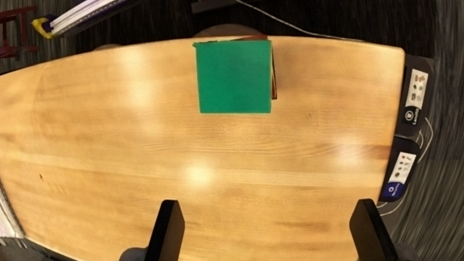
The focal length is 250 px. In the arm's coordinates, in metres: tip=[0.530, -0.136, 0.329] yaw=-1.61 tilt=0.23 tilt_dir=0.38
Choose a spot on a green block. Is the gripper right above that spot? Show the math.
Green block: at (246, 73)
Where the gripper would land: (274, 95)
Error right in the picture ≈ -0.016 m
Error up in the picture ≈ 0.055 m
Picture right, in the arm's axes = (cos(yaw), sin(yaw)) = (cos(-1.61), sin(-1.61)) = (-0.039, -0.999)
Picture up, in the arm's axes = (-sin(yaw), cos(yaw)) = (0.999, -0.039)
Move = error right · picture right + error up · picture up = -0.016 · (-0.039, -0.999) + 0.055 · (0.999, -0.039) = (0.056, 0.014) m
New position = tip + move = (0.530, -0.136) + (0.056, 0.014) = (0.586, -0.122) m
Length of the move = √(0.056² + 0.014²) = 0.058 m
Lined up (within 0.02 m)? 0.058 ≥ 0.02, so no
